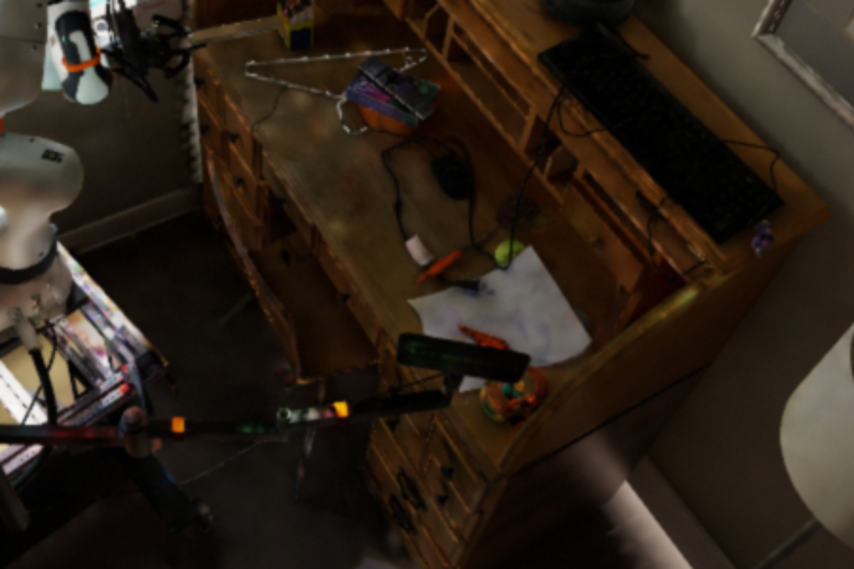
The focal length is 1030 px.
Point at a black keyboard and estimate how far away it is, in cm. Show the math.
Location: (718, 192)
Opposite edges: (590, 61), (753, 224)
Size in pixels = √((753 − 590)² + (224 − 61)²) = 231 px
Real size ≈ 37.9 cm
Distance from the camera = focal length × real size ÷ size in pixels = 1030 × 37.9 ÷ 231 = 169.0 cm
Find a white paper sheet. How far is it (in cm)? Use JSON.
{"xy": [536, 312], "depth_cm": 193.5}
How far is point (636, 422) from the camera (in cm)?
197.9
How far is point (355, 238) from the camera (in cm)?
201.6
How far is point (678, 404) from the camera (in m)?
2.08
